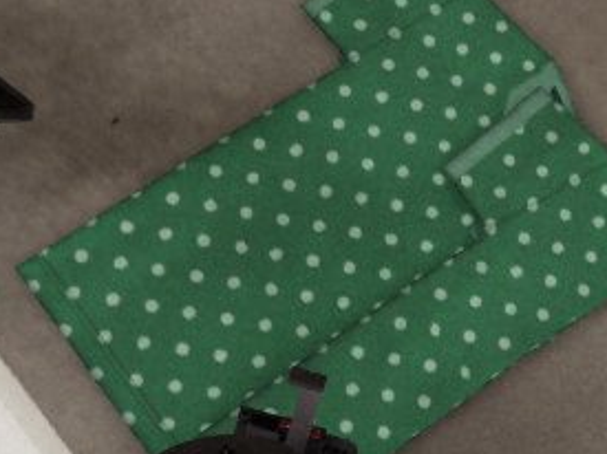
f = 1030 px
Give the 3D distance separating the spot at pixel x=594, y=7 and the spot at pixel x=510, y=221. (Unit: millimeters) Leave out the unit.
189

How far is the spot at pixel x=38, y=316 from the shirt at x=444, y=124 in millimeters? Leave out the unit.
308

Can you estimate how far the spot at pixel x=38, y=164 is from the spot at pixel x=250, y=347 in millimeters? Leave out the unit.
189

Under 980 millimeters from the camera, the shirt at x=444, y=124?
Yes

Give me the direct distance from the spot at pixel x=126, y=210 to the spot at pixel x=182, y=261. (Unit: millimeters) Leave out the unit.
51

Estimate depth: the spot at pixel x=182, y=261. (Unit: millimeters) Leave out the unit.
724

